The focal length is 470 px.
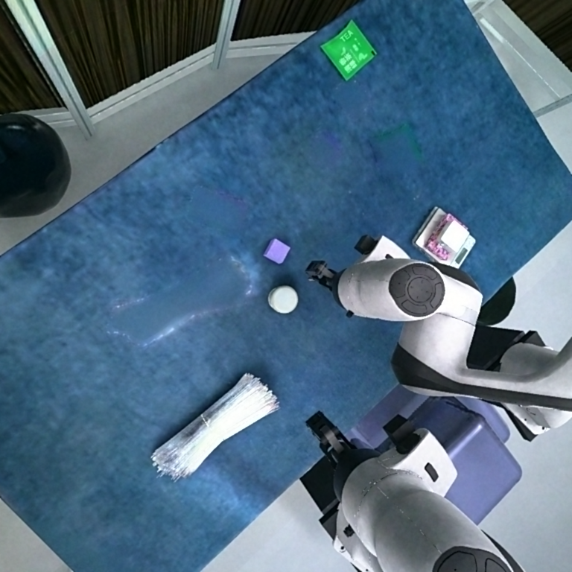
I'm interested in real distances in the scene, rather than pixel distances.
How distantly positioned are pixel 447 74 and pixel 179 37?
746 millimetres

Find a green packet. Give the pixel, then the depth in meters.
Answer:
(345, 58), 1.007 meters

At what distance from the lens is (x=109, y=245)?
35.27 inches

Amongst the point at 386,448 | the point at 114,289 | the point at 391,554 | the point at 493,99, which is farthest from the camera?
the point at 386,448

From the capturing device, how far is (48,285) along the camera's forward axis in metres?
0.870

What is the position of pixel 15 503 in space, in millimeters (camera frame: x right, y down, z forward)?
(-500, 402, 859)

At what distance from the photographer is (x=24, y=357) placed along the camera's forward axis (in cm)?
86.2

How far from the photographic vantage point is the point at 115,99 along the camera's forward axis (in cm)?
144.1

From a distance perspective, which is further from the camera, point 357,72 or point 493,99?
point 493,99

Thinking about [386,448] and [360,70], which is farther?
[386,448]

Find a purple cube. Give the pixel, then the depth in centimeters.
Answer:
(278, 252), 94.3 centimeters

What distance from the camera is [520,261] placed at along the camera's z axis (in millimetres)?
1125

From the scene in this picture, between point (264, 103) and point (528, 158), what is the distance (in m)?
0.657

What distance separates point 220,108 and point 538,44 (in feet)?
4.455

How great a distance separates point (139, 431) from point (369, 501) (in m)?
0.592

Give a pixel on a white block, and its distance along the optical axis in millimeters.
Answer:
(453,234), 1007 millimeters

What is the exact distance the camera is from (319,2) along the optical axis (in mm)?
1394

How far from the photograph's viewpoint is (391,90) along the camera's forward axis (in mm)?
1041

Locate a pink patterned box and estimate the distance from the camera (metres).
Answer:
[443,252], 1.032 metres

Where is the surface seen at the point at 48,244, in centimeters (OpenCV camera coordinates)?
(-44.4, -7.7, 87.0)

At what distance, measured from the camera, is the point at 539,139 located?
1.138 m
